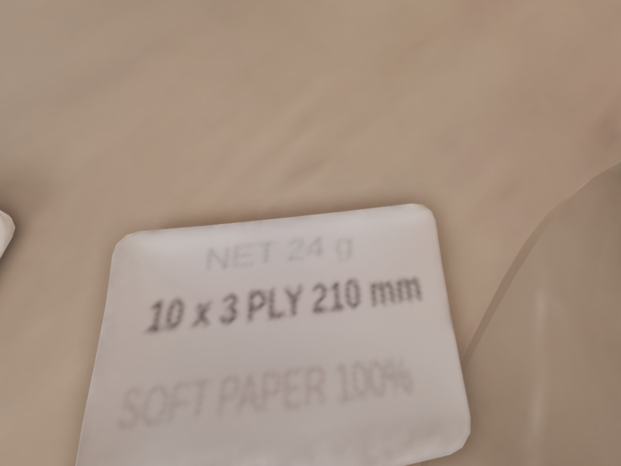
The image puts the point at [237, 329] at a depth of 0.096 meters.
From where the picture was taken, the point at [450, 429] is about 0.085 meters away.
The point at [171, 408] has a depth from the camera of 0.087 meters.
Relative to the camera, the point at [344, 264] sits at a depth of 0.104 meters.
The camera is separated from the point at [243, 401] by 0.087 meters.
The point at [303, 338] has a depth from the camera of 0.095 meters.
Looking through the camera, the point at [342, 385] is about 0.089 meters away.
